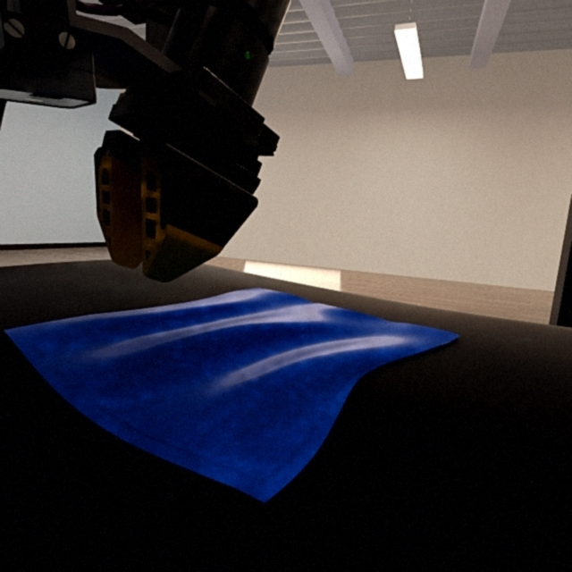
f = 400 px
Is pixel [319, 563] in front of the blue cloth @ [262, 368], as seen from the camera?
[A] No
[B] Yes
[B] Yes
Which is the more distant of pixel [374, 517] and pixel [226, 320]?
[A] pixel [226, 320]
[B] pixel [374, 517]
[A] pixel [226, 320]
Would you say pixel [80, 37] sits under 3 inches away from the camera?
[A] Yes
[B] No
[B] No
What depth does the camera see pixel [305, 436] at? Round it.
5 inches
